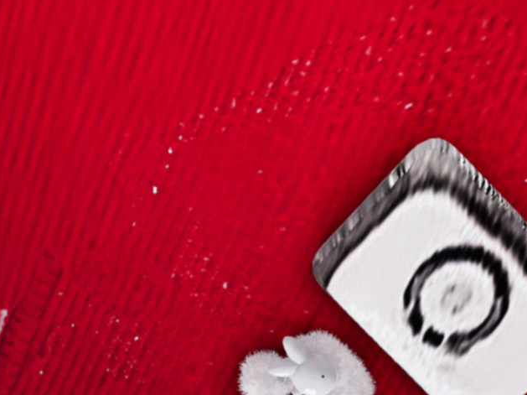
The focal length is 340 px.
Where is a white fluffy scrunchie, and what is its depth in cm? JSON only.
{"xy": [339, 391], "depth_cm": 15.0}
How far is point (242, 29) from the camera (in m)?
0.151
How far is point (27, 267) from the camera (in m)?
0.163
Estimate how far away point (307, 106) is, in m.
0.154
